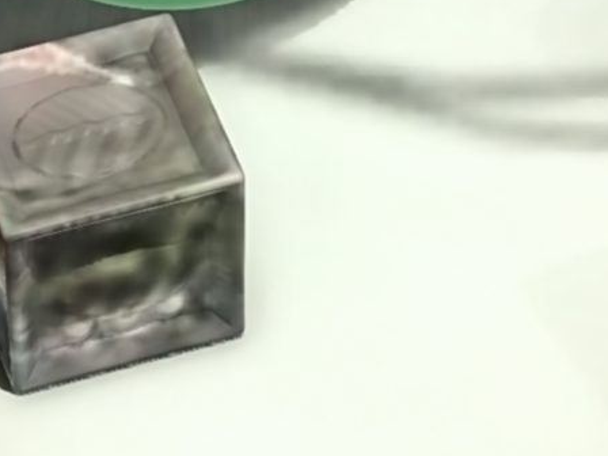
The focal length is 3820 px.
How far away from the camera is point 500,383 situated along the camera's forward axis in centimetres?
85.3

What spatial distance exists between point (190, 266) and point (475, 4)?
0.128 metres

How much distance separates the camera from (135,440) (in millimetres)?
842

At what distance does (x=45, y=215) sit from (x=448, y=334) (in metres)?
0.103

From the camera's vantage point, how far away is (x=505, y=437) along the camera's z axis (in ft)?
2.763

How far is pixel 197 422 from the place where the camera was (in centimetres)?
84.5

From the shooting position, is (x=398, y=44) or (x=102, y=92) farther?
(x=398, y=44)

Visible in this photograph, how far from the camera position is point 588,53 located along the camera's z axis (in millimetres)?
922

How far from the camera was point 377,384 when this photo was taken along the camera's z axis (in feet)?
2.797

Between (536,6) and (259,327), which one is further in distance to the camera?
(536,6)

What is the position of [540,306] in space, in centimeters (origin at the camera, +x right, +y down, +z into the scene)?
(5.4, 1.8, 86.8)

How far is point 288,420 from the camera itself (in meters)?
0.846

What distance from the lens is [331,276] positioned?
0.874 metres

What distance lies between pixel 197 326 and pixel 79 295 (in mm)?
34

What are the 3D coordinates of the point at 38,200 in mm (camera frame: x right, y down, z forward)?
(-57, -6, 822)

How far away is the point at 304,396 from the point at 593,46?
0.130 metres

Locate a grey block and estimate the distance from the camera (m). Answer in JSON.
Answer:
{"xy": [75, 277], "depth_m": 0.832}

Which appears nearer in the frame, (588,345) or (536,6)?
(588,345)
